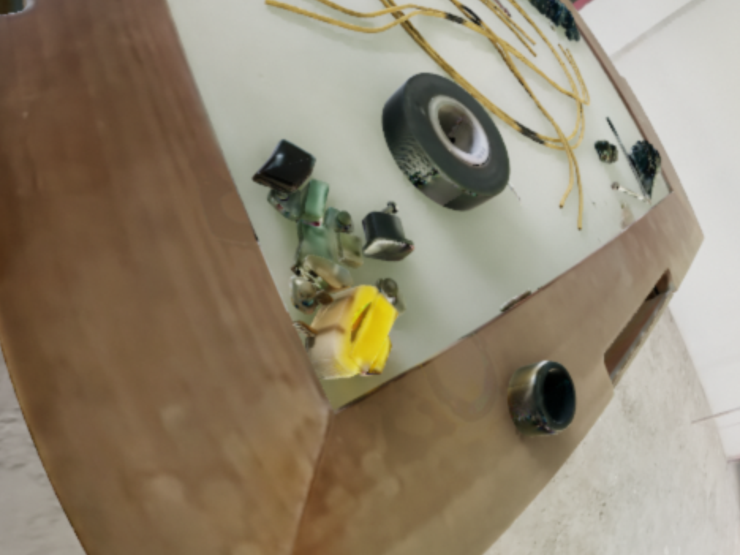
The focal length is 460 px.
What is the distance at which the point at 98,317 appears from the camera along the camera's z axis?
11.6cm

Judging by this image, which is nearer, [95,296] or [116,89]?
[95,296]

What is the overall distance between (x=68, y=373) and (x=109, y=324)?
19 mm

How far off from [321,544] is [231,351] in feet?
0.228

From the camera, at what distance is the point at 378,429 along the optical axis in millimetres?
158

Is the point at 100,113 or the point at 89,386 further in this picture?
the point at 100,113

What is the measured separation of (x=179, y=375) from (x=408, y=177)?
142 millimetres

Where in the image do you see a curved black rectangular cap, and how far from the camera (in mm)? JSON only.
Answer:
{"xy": [275, 171], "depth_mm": 159}

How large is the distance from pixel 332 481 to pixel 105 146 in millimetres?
135

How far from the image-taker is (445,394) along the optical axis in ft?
0.592

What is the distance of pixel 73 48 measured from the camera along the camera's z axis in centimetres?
13.3

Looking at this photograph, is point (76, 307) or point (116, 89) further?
point (116, 89)

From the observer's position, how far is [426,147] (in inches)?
8.09

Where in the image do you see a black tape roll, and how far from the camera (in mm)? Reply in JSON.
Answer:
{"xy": [418, 149], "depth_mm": 206}

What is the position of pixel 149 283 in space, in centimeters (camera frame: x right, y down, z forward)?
(-6.7, 0.2, 12.8)

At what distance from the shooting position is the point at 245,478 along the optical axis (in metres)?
0.126

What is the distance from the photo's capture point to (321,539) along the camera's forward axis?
13.2cm

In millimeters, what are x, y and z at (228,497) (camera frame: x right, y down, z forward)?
(-41, 65, 121)

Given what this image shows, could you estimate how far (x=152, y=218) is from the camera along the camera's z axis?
5.31 inches
